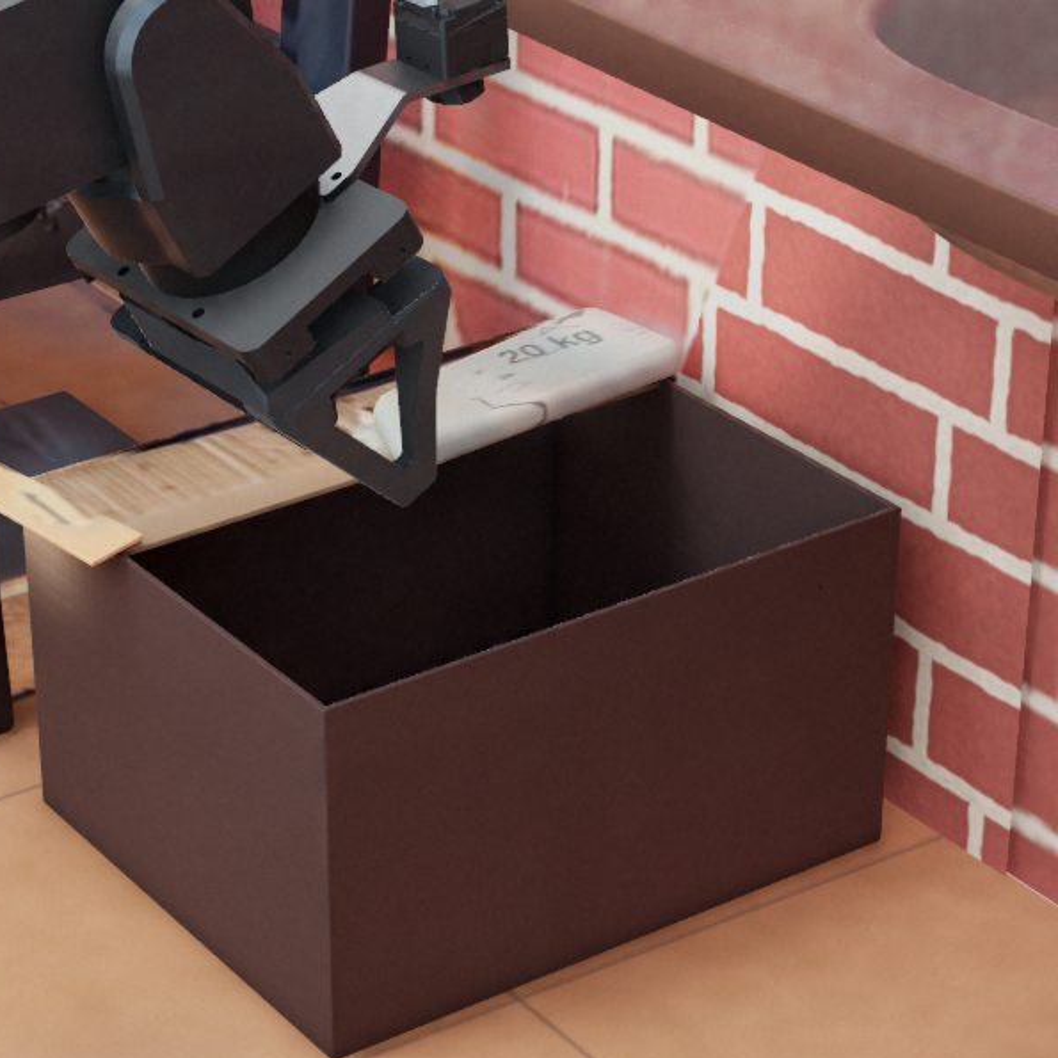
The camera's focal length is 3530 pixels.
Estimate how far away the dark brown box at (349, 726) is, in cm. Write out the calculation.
Actual span ≈ 63.3 cm
Endpoints: (39, 743), (888, 699)
Span in pixels = √((888 - 39)² + (743 - 699)²) = 850 px
Depth = focal length × actual span / span in pixels = 3530 × 63.3 / 850 = 262.9 cm
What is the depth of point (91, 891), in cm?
264.0
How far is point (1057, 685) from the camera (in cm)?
249.5
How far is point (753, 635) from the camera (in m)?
2.486
